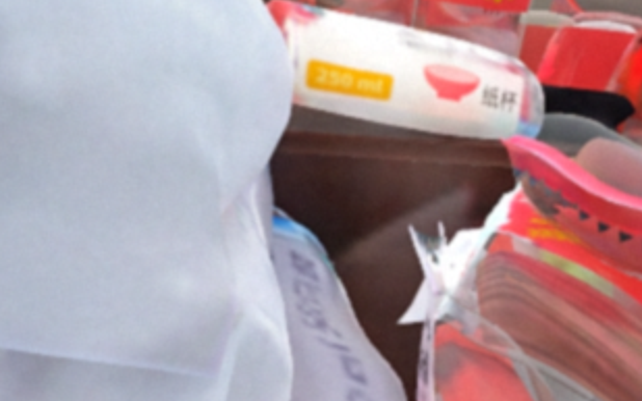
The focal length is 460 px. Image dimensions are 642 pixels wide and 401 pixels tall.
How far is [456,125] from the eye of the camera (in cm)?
36.0

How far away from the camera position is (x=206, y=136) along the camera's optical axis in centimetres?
8.1

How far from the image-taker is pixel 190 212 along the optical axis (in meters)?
0.074

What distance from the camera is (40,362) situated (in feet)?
0.270

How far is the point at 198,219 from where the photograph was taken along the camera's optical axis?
75mm

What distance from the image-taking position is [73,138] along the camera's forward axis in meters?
0.068

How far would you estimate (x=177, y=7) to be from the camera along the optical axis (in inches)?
3.05

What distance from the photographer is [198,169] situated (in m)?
0.077

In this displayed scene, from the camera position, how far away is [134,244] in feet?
0.224

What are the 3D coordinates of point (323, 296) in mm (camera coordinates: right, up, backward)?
(1, -46, -225)
